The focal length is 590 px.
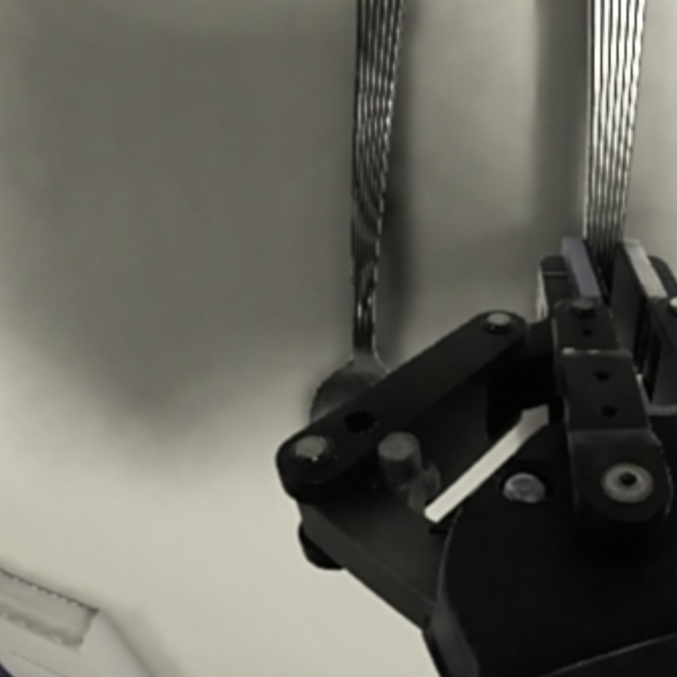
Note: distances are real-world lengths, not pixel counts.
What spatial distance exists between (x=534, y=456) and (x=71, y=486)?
0.975 ft

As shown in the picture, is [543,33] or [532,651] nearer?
[532,651]

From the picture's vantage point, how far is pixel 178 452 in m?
0.264

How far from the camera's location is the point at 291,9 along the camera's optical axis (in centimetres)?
15.0

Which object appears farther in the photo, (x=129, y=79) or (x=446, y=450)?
(x=129, y=79)

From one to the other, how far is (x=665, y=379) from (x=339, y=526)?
70mm

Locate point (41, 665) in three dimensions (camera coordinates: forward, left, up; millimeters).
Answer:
(434, 276, -293)

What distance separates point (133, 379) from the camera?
0.245 metres

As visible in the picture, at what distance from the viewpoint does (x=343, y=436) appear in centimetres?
9.3

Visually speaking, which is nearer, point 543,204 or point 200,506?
point 543,204

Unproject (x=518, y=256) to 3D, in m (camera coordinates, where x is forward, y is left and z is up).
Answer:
(0.174, -0.055, 0.025)

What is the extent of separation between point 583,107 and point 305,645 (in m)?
0.343

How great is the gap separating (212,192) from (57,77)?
73 mm

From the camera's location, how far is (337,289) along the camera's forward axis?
7.72 inches

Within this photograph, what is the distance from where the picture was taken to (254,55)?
0.526ft

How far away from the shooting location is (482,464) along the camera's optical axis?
22.5 cm

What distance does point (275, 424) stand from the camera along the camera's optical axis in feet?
0.779
